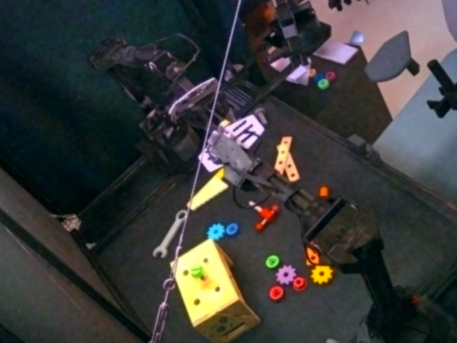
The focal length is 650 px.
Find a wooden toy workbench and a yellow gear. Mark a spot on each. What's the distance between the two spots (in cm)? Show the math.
Wooden toy workbench: pixel (212, 322), depth ≈ 151.3 cm
Yellow gear: pixel (316, 274), depth ≈ 156.8 cm
Offset across the image ≈ 27.3 cm
Depth offset = 156.8 − 151.3 = 5.5 cm
Straight-line distance = √(offset across the image² + depth offset²) = √(27.3² + 5.5²) = 27.8 cm
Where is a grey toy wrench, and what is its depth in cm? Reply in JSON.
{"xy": [163, 250], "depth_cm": 186.6}
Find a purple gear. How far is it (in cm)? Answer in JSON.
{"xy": [291, 272], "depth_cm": 160.7}
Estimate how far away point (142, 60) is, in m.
1.577
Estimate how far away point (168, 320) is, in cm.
171.3
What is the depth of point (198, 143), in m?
2.035
